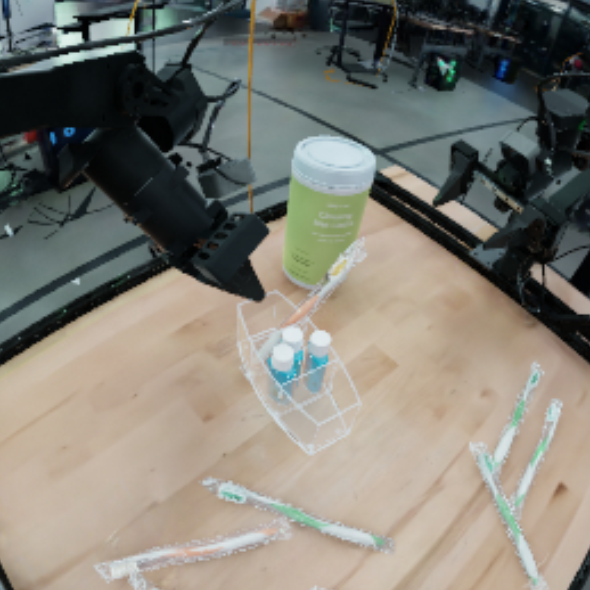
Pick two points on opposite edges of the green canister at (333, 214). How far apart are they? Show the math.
Real size: about 10.0 cm
Opposite edges: (287, 209), (361, 217)
Apparent size = sqrt((361 - 287)^2 + (217 - 209)^2) = 74 px
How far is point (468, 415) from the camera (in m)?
0.52
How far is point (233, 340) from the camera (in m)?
0.54
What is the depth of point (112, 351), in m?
0.49
